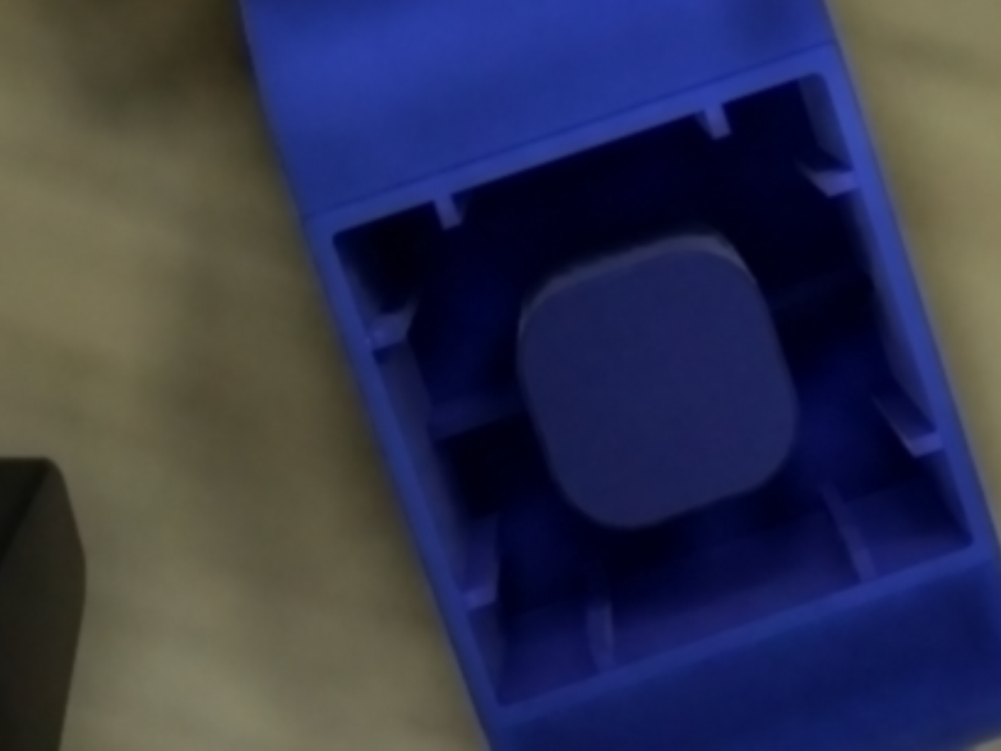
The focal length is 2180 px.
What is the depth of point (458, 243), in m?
0.139
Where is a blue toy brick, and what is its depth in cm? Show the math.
Position in the image: (593, 42)
Edges: (372, 423), (905, 250)
Size in pixels = sqrt((905 - 372)^2 + (423 - 250)^2) = 560 px
Actual size: about 3.2 cm
Depth = focal length * actual size / size in pixels = 2180 * 3.2 / 560 = 12.5 cm
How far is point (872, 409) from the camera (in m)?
0.143
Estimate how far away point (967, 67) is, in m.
0.148
